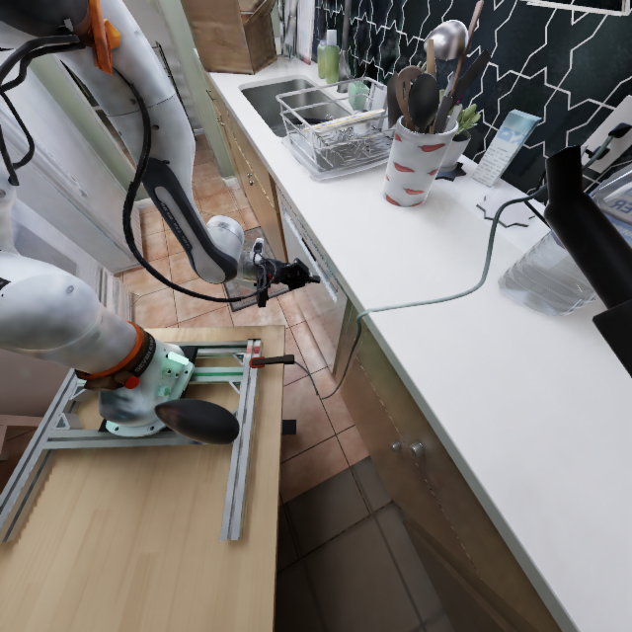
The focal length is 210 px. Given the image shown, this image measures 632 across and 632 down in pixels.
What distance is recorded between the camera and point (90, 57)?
0.261 metres

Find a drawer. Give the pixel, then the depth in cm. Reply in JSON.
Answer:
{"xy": [495, 575], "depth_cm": 37.7}

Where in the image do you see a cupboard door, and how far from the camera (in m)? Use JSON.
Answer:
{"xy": [420, 503], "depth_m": 0.616}

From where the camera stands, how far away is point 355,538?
99.3 cm

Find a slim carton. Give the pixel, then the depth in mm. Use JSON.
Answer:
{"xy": [515, 131], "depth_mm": 554}

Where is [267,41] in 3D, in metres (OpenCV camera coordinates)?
(-0.291, -1.629, 1.270)

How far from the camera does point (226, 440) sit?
0.471 meters

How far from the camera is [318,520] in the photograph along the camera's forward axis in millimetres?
1025

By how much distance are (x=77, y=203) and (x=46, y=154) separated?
0.257m

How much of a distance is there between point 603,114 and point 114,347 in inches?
43.95

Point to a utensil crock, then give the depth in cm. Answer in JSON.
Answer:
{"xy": [408, 170], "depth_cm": 53.8}

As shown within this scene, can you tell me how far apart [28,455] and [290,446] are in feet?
3.078

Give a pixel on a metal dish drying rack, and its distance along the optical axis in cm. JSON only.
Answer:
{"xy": [311, 142], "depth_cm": 63.8}

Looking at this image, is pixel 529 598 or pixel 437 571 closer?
pixel 529 598

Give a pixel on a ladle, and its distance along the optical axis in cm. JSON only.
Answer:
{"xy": [443, 40], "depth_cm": 44.1}

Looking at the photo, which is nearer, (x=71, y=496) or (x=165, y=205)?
(x=165, y=205)

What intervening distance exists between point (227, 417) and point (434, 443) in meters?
0.427

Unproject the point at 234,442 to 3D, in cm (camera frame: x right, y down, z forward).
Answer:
(-18.4, 28.7, 48.4)

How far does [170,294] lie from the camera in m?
1.675

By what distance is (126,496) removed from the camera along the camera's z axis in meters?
0.475

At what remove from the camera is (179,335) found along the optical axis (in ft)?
2.206

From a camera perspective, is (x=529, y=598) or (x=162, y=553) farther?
(x=162, y=553)

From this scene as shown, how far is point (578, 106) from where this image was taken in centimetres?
49.8
